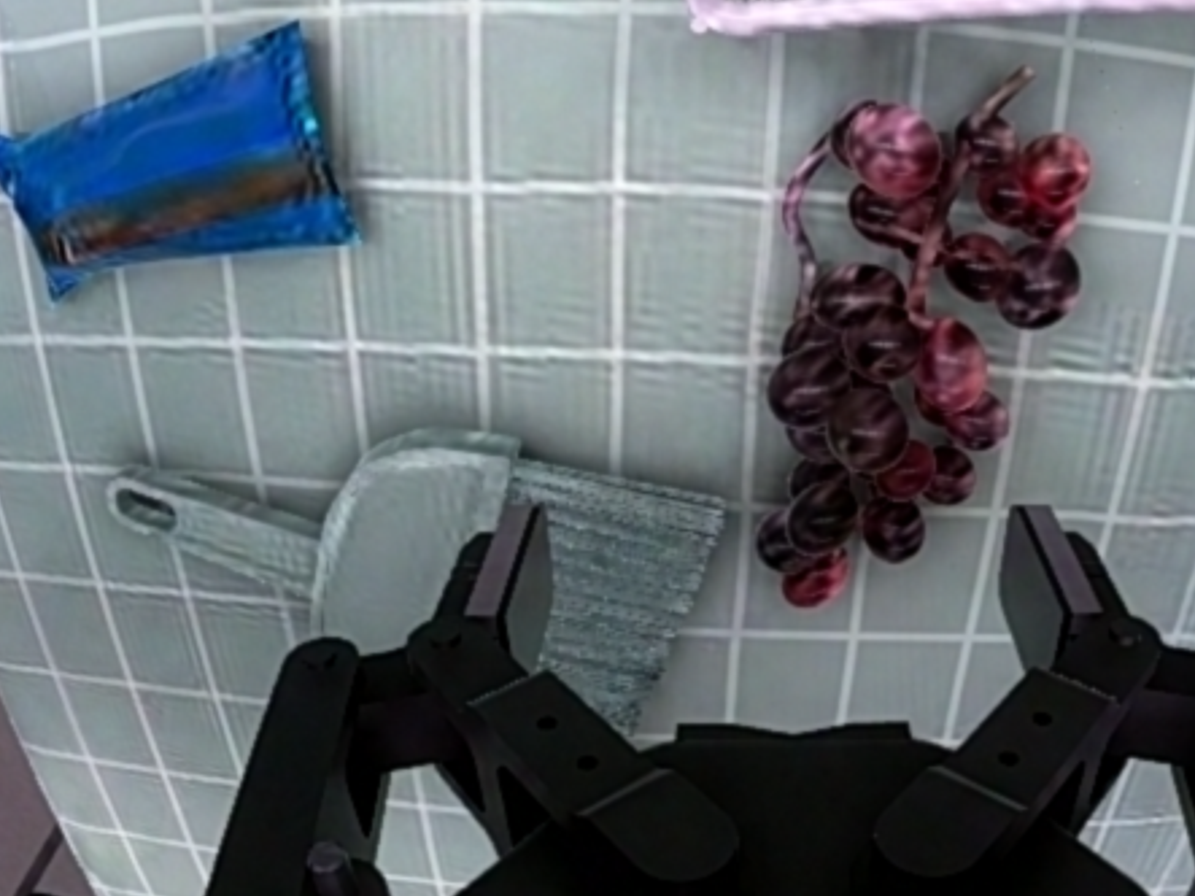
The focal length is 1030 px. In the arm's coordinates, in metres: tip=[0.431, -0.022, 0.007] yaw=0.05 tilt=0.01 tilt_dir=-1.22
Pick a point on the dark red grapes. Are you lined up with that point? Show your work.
Dark red grapes: at (880, 346)
Where the gripper would land: (764, 337)
Offset right in the picture ≈ 0.028 m
Offset up in the picture ≈ 0.010 m
Picture right, in the arm's axes = (cos(yaw), sin(yaw)) = (cos(0.05), sin(0.05)) = (0.999, 0.050)
Picture up, in the arm's axes = (-sin(yaw), cos(yaw)) = (-0.050, 0.999)
Move = offset right * picture right + offset up * picture up = 0.028 * (0.999, 0.050) + 0.010 * (-0.050, 0.999) = (0.027, 0.011) m
New position = tip + move = (0.431, -0.022) + (0.027, 0.011) = (0.458, -0.011) m
Length of the move = sqrt(0.027^2 + 0.011^2) = 0.029 m
Lined up (within 0.02 m)? 0.029 >= 0.02, so no
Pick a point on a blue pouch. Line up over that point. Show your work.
Blue pouch: at (217, 165)
Where the gripper would land: (764, 337)
Offset right in the picture ≈ -0.144 m
Offset up in the picture ≈ 0.059 m
Picture right, in the arm's axes = (cos(yaw), sin(yaw)) = (cos(0.05), sin(0.05)) = (0.999, 0.050)
Picture up, in the arm's axes = (-sin(yaw), cos(yaw)) = (-0.050, 0.999)
Move = offset right * picture right + offset up * picture up = -0.144 * (0.999, 0.050) + 0.059 * (-0.050, 0.999) = (-0.147, 0.052) m
New position = tip + move = (0.431, -0.022) + (-0.147, 0.052) = (0.284, 0.030) m
Length of the move = sqrt((-0.147)^2 + 0.052^2) = 0.156 m
Lined up before moving (within 0.02 m)? 0.156 >= 0.02, so no
